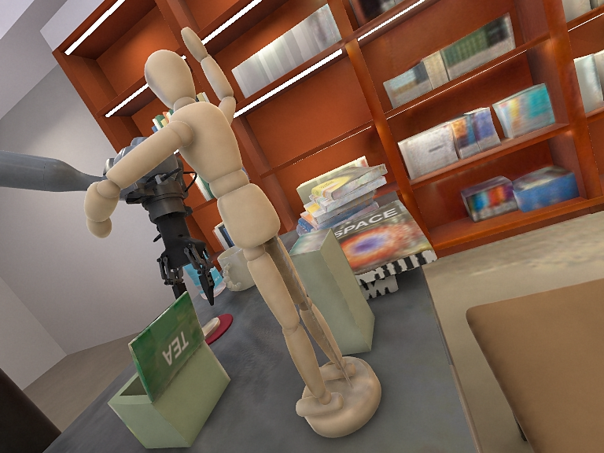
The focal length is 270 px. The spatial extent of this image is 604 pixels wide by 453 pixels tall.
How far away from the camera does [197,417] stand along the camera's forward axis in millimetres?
300

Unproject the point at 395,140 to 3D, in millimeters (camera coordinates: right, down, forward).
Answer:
(605, -559, 1754)

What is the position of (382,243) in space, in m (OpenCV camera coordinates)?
(0.121, 0.025, 0.405)

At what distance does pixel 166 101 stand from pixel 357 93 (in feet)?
5.762

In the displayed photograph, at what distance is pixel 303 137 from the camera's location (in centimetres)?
187.2

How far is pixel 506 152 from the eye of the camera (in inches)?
56.44

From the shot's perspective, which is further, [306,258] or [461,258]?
[461,258]

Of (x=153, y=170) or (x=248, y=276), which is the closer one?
(x=153, y=170)

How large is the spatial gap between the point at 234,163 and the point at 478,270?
1639 millimetres

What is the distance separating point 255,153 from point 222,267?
136.8 centimetres

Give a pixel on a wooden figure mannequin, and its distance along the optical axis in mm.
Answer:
(329, 404), 223 mm

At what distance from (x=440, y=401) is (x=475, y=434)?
1.19 inches

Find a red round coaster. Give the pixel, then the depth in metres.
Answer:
(222, 318), 0.527 metres

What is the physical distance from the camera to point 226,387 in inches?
13.57

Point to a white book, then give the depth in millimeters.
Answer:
(324, 202), 658 millimeters

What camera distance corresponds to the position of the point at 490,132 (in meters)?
1.509

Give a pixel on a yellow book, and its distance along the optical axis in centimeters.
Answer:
(339, 184), 66.5 centimeters

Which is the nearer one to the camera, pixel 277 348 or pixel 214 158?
pixel 214 158

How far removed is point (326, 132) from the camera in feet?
5.998

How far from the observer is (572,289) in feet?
1.943

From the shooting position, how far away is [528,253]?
4.607 feet
